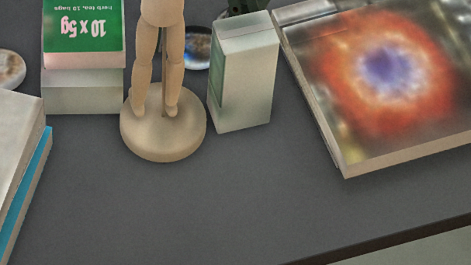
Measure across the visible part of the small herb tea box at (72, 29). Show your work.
True span: about 7.7 cm
Edge pixels: (43, 30), (124, 28)
Apparent span = sqrt((124 - 43)^2 + (30 - 28)^2) = 81 px
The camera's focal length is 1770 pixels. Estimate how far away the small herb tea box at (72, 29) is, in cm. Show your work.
Distance from the camera = focal length * true span / apparent span = 1770 * 7.7 / 81 = 168.3 cm
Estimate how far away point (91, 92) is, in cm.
168.3
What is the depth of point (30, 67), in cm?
174.4
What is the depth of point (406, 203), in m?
1.67
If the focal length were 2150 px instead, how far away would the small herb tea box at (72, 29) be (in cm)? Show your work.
Distance from the camera = focal length * true span / apparent span = 2150 * 7.7 / 81 = 204.4 cm
